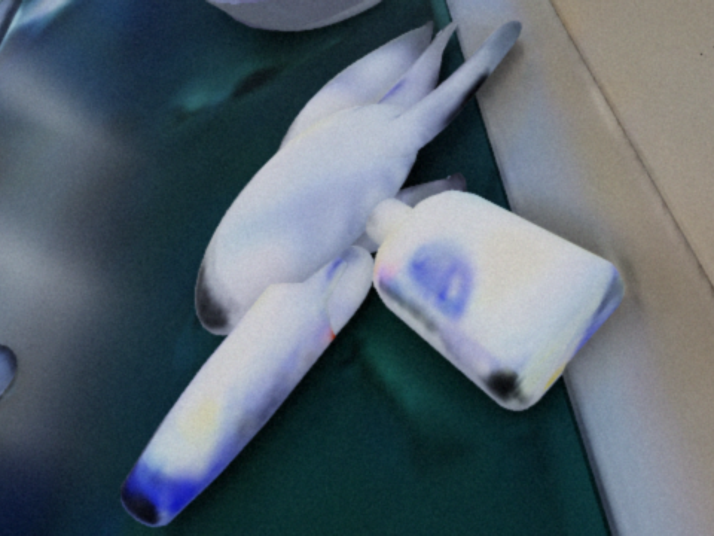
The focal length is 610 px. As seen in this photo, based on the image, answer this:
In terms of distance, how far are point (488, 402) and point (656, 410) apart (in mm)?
37

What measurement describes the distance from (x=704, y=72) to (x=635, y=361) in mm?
74

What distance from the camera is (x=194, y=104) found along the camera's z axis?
0.303m

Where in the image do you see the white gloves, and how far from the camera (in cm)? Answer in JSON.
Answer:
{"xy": [354, 124], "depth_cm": 19.4}

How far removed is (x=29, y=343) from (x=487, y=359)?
0.220 meters

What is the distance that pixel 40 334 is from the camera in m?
0.265

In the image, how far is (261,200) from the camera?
7.25 inches

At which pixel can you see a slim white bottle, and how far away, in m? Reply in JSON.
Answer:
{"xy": [292, 347], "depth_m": 0.161}

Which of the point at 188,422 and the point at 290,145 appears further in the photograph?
the point at 290,145

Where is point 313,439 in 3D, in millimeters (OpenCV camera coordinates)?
(-12, 46, 163)

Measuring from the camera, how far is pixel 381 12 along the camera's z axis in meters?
0.257

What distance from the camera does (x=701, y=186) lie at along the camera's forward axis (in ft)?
0.433

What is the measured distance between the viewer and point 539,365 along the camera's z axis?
0.126 m

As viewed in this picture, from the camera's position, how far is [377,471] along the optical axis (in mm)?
149

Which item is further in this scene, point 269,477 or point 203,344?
point 203,344

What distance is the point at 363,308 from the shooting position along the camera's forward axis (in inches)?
7.00

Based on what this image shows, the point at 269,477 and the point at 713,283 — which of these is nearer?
the point at 713,283

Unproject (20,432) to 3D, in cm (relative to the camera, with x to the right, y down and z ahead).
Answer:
(-12.9, 6.3, 23.5)
